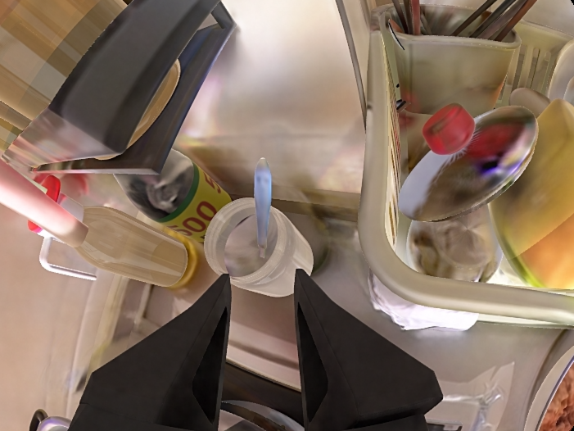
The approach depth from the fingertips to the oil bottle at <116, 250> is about 13.2 cm.
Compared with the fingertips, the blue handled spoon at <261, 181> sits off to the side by 0.2 cm to the left.
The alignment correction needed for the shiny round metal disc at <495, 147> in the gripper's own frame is 16.5 cm to the right and 6.2 cm up.
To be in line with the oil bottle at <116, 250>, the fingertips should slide 17.3 cm to the left.
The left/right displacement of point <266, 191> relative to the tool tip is 0.2 cm to the right.
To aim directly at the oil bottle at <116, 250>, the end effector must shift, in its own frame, down.
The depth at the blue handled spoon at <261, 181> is 21.8 cm.
